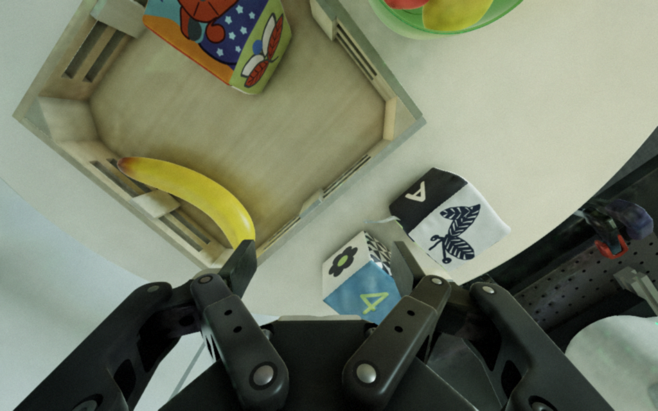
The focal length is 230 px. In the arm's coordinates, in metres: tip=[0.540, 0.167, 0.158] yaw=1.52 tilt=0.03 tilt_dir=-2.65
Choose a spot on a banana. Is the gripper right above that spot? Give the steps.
Banana: pixel (196, 194)
Spot straight below the gripper: (327, 200)
Offset right in the image ≈ -0.150 m
Offset up in the image ≈ 0.002 m
Image right, in the arm's axes = (cos(yaw), sin(yaw)) = (cos(1.52), sin(1.52)) = (0.051, 0.999)
Image up, in the arm's axes = (-sin(yaw), cos(yaw)) = (-0.999, 0.051)
Move = offset right · image right + offset up · image up = -0.150 · (0.051, 0.999) + 0.002 · (-0.999, 0.051) = (-0.010, -0.150) m
Goal = tip + move = (0.540, 0.167) + (-0.010, -0.150) = (0.530, 0.017) m
Length of the move = √((-0.010)² + (-0.150)²) = 0.150 m
Lined up (within 0.02 m)? 0.150 ≥ 0.02, so no
